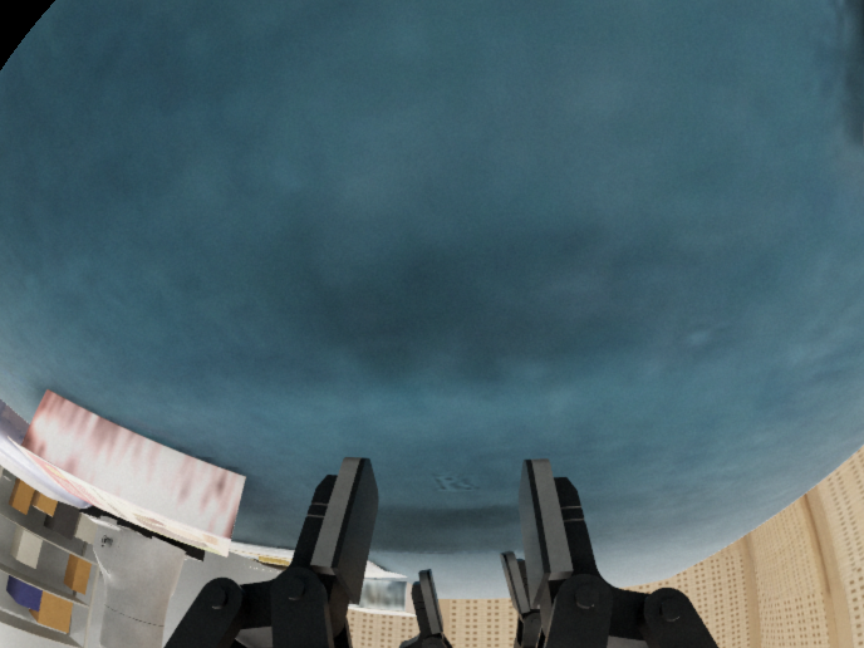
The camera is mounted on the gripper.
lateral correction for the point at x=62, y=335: left
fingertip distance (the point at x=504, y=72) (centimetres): 10.3
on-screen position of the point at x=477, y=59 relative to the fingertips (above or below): above
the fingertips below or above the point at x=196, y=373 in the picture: below
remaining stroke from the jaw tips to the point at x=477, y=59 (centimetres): 0.5
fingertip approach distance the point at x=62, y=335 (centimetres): 2.6
